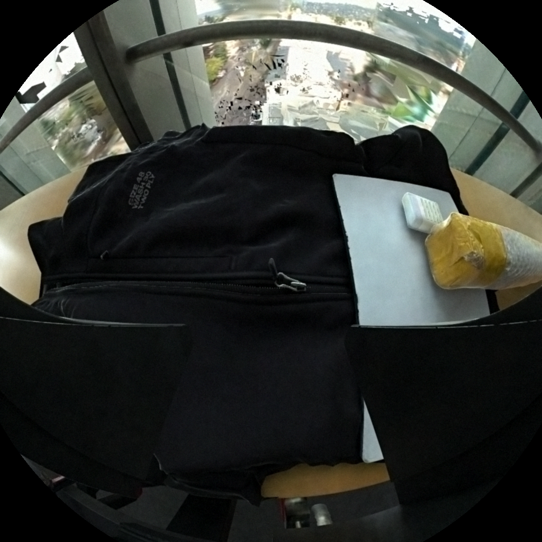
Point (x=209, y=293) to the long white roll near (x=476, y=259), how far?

225 millimeters

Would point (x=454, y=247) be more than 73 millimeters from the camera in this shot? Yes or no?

yes

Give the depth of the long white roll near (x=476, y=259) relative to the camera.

120 millimeters

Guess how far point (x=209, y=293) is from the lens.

162 millimeters

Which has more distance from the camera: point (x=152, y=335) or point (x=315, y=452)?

point (x=315, y=452)

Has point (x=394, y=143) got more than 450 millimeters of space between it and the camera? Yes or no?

no

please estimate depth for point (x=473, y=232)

130 millimeters

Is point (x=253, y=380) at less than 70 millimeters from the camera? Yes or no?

no

